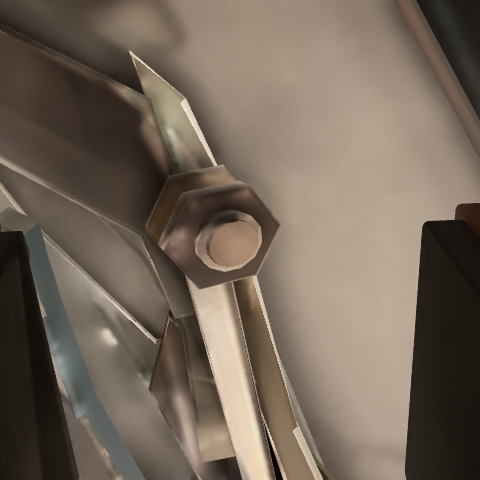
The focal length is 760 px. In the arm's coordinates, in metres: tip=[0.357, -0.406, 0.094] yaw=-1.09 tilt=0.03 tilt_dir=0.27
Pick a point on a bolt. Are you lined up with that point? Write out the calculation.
Bolt: pixel (221, 217)
Going straight down, the gripper lands at: (223, 216)
Offset right in the image ≈ -0.001 m
Offset up in the image ≈ 0.000 m
Image right, in the arm's axes = (cos(yaw), sin(yaw)) = (cos(-1.09), sin(-1.09)) = (0.462, -0.887)
Image up, in the arm's axes = (-sin(yaw), cos(yaw)) = (0.887, 0.462)
Move = offset right * image right + offset up * image up = -0.001 * (0.462, -0.887) + 0.000 * (0.887, 0.462) = (0.000, 0.001) m
Target = tip + move = (0.357, -0.406) + (0.000, 0.001) = (0.357, -0.405) m
Distance to move = sqrt(0.000^2 + 0.001^2) = 0.001 m
Lined up (within 0.02 m)? 0.001 < 0.02, so yes
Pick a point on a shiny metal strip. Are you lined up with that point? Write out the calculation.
Shiny metal strip: pixel (242, 401)
Going straight down, the gripper lands at: (223, 216)
Offset right in the image ≈ 0.002 m
Offset up in the image ≈ -0.039 m
Image right, in the arm's axes = (cos(yaw), sin(yaw)) = (cos(-1.09), sin(-1.09)) = (0.462, -0.887)
Image up, in the arm's axes = (-sin(yaw), cos(yaw)) = (0.887, 0.462)
Move = offset right * image right + offset up * image up = 0.002 * (0.462, -0.887) + (-0.039) * (0.887, 0.462) = (-0.034, -0.020) m
Target = tip + move = (0.357, -0.406) + (-0.034, -0.020) = (0.323, -0.426) m
Distance to move = sqrt((-0.034)^2 + (-0.020)^2) = 0.039 m
Lined up (within 0.02 m)? 0.039 >= 0.02, so no
